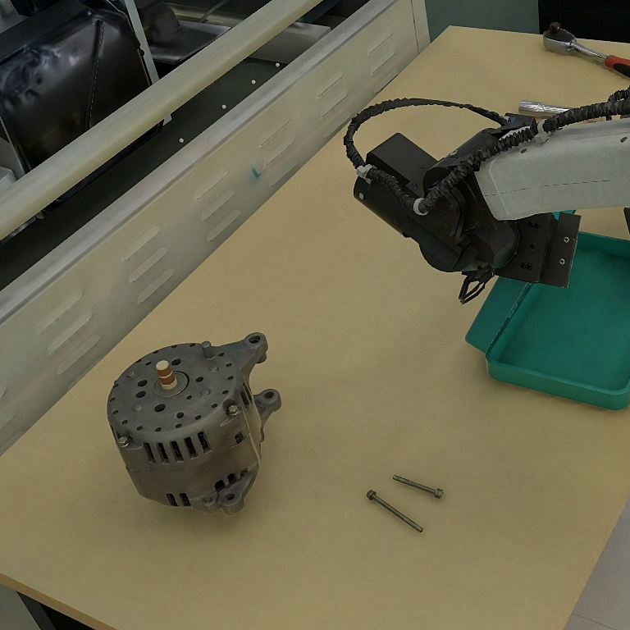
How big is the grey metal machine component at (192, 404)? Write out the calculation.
Actual size ≈ 13.5 cm
Edge pixels: (107, 417), (253, 395)
Size in the image = √((253 − 107)² + (417 − 395)²) = 148 px
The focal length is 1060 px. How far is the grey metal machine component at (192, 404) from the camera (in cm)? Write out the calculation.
Distance = focal length × actual size / size in the image = 1060 × 13.5 / 148 = 96.7 cm
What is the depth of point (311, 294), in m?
1.294
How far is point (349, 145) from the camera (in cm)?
89.0
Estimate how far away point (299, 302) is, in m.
1.286
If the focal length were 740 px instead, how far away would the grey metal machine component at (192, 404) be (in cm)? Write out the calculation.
Distance = focal length × actual size / size in the image = 740 × 13.5 / 148 = 67.5 cm
